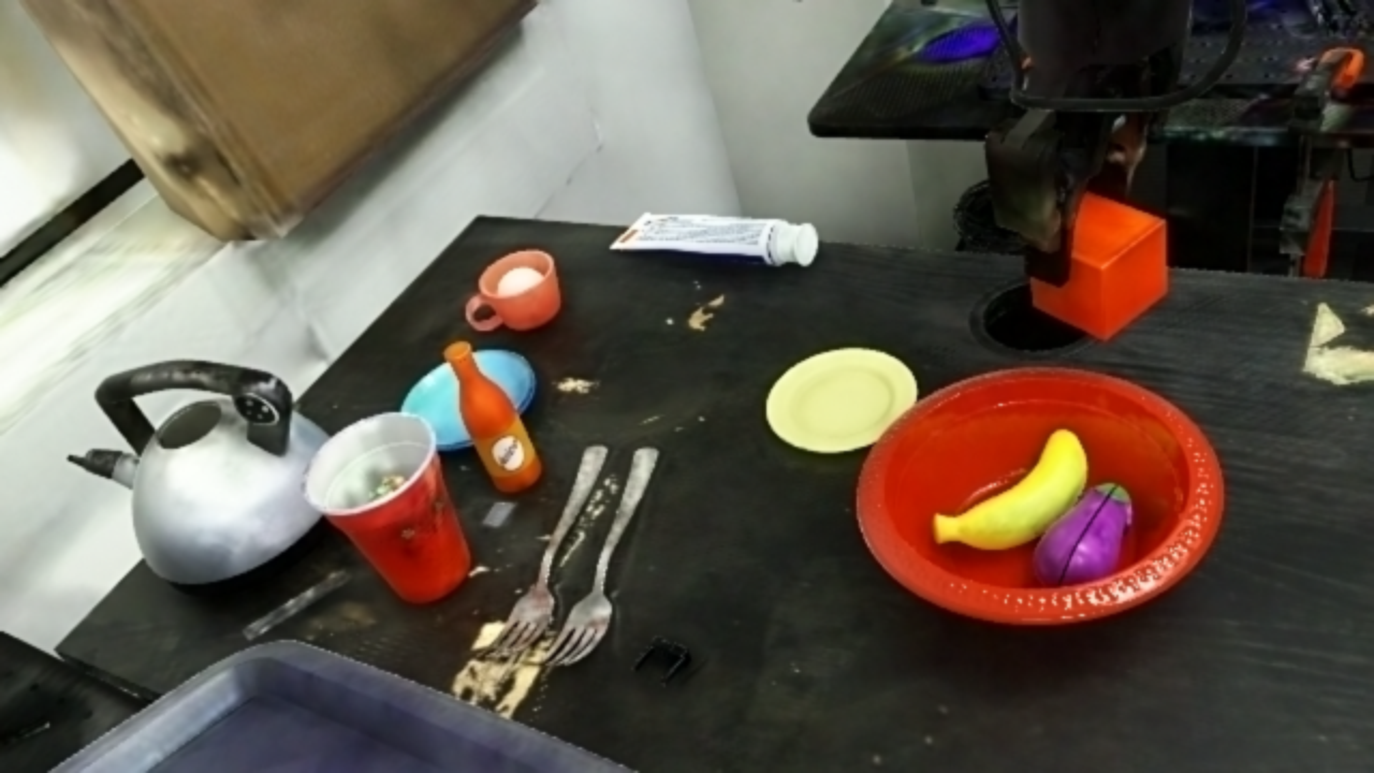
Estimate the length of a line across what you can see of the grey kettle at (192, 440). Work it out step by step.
Real span ≈ 15.6 cm
Opposite edges: (137, 367), (290, 568)
Span in the image = √((290 − 137)² + (568 − 367)²) = 253 px
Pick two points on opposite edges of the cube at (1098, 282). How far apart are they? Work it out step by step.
Real span ≈ 6.3 cm
Opposite edges: (1077, 326), (1135, 210)
Span in the image = √((1135 − 1077)² + (326 − 210)²) = 130 px
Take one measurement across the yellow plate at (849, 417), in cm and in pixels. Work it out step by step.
Real span ≈ 9.5 cm
Opposite edges: (766, 411), (916, 389)
Span in the image = √((916 − 766)² + (411 − 389)²) = 152 px
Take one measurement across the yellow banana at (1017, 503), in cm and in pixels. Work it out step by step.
Real span ≈ 8.1 cm
Opposite edges: (961, 543), (1085, 457)
Span in the image = √((1085 − 961)² + (543 − 457)²) = 151 px
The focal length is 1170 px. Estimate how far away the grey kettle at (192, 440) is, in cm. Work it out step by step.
Distance = focal length × real span ÷ span in the image = 1170 × 15.6 ÷ 253 = 72.1 cm
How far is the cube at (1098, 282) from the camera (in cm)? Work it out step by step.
Distance = focal length × real span ÷ span in the image = 1170 × 6.3 ÷ 130 = 56.7 cm
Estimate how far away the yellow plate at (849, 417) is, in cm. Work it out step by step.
Distance = focal length × real span ÷ span in the image = 1170 × 9.5 ÷ 152 = 73.1 cm
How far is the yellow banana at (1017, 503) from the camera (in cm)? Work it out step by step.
Distance = focal length × real span ÷ span in the image = 1170 × 8.1 ÷ 151 = 62.8 cm
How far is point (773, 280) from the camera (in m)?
0.866
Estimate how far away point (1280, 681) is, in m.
0.531
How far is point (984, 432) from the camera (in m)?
0.655
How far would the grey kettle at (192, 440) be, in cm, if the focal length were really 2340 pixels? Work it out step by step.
Distance = focal length × real span ÷ span in the image = 2340 × 15.6 ÷ 253 = 144.3 cm
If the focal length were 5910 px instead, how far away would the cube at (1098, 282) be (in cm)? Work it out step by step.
Distance = focal length × real span ÷ span in the image = 5910 × 6.3 ÷ 130 = 286.4 cm
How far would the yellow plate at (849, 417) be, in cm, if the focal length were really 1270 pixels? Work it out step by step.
Distance = focal length × real span ÷ span in the image = 1270 × 9.5 ÷ 152 = 79.4 cm
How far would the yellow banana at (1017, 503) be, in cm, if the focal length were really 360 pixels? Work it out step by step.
Distance = focal length × real span ÷ span in the image = 360 × 8.1 ÷ 151 = 19.3 cm
